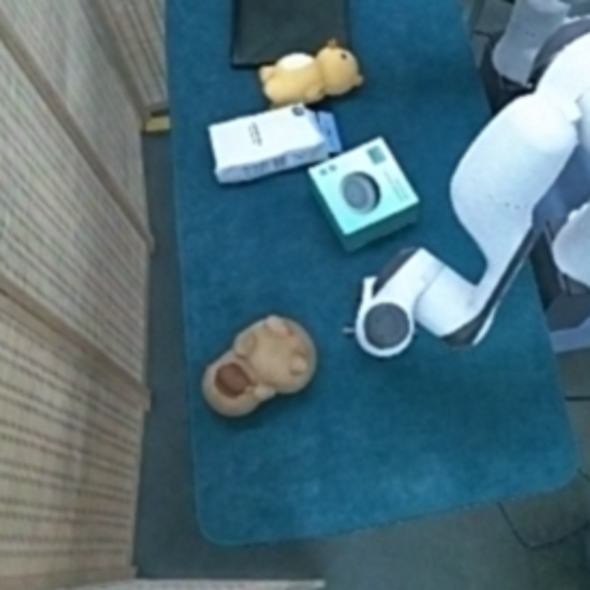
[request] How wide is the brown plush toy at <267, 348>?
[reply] About 0.13 metres, judging by the image.
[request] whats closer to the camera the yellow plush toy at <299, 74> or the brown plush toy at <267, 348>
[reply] The brown plush toy is the nearer one.
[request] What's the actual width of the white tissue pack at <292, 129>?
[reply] 0.13 metres
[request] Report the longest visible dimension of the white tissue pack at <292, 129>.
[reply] About 0.27 metres, I think.
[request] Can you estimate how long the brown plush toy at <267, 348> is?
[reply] Looks like 0.22 metres.
